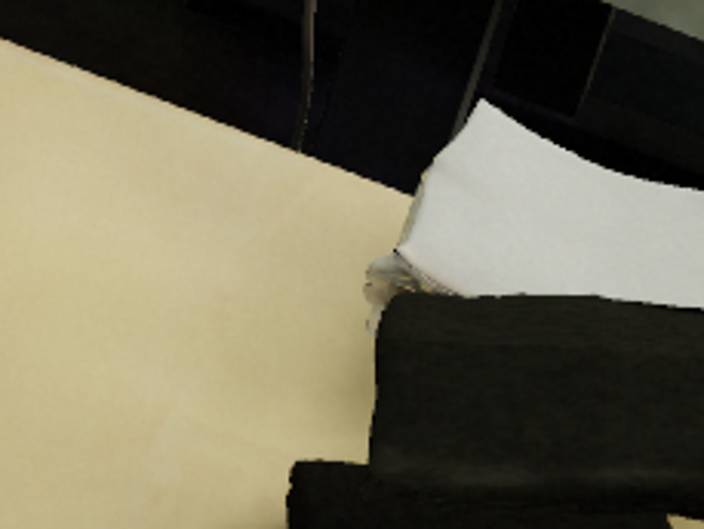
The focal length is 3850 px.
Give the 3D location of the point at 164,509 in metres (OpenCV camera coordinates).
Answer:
(-0.074, 0.096, 1.514)

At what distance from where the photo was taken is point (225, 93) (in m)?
3.33

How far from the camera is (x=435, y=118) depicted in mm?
2324

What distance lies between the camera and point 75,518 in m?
1.49

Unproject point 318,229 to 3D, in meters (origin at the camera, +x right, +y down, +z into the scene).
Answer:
(-0.015, -0.016, 1.722)

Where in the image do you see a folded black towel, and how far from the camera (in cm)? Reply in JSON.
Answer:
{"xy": [551, 438], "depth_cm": 136.1}

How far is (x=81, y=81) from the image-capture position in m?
1.78

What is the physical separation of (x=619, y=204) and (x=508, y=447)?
0.34m

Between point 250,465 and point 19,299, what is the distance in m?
0.13

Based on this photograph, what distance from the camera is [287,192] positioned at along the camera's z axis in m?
1.74

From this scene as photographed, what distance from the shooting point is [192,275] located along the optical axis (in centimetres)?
166.2

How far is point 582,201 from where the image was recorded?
1.67 metres

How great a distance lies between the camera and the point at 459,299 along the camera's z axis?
1465mm
